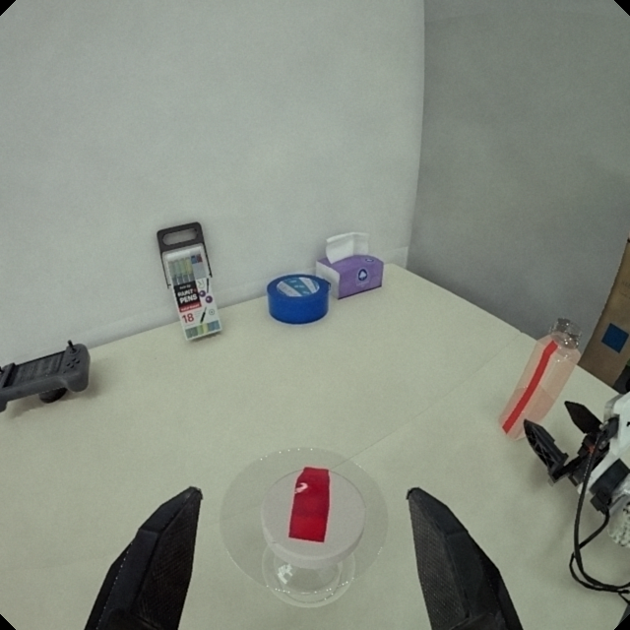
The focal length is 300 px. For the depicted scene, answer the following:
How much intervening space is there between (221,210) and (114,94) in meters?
0.293

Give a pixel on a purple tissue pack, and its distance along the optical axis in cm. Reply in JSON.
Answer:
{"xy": [359, 277], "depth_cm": 62.5}

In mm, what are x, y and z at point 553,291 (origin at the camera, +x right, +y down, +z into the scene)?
(504, -49, 490)

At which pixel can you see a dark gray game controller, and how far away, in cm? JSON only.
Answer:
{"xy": [60, 372], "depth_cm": 31.5}

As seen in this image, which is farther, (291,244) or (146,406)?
(291,244)

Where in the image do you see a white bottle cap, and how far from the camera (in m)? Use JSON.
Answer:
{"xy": [332, 506], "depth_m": 0.092}

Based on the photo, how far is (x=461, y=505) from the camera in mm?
244

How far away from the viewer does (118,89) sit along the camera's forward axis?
0.301m

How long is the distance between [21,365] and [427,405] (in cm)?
64.9

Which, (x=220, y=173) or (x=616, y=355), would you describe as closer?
(x=220, y=173)

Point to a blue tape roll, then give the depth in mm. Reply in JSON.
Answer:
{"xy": [292, 292], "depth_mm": 611}

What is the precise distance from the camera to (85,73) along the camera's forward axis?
0.254m

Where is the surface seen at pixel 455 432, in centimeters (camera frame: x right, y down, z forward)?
(17.7, 14.8, 32.9)

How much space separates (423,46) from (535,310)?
28.26 inches

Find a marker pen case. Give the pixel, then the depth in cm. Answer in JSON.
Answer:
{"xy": [194, 299], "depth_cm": 47.3}

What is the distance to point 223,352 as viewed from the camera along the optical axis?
0.468 metres

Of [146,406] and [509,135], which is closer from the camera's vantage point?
[146,406]

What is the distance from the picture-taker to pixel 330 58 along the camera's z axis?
447mm

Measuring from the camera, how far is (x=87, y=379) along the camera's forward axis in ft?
1.109

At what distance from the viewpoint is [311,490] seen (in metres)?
0.097

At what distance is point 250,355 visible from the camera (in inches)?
18.22

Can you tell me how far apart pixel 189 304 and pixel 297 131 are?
1.250ft
